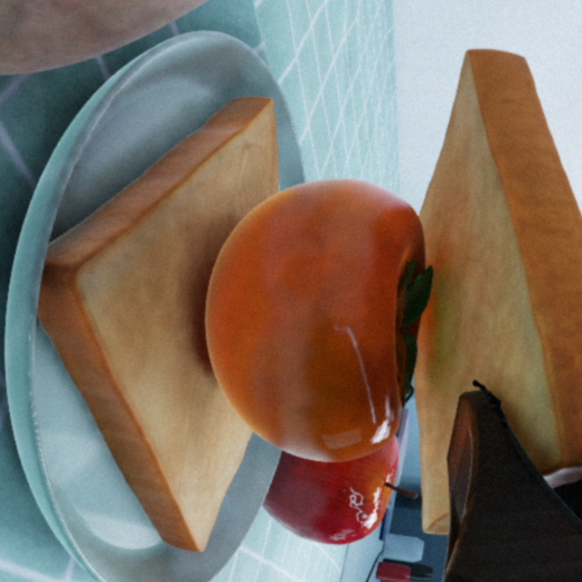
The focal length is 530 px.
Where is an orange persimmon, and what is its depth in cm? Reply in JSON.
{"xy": [302, 281], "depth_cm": 11.9}
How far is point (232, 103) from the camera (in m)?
0.17
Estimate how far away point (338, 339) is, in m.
0.12
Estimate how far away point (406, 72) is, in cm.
62.9
